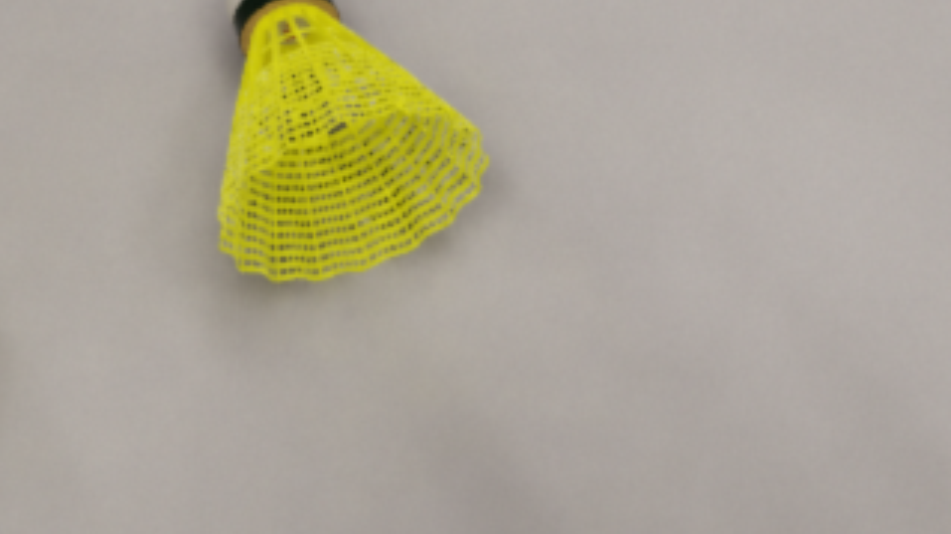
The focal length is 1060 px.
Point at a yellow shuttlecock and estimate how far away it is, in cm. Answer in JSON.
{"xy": [278, 1], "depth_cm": 26.0}
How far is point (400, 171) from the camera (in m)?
0.274
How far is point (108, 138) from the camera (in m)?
0.272
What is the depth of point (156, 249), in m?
0.265
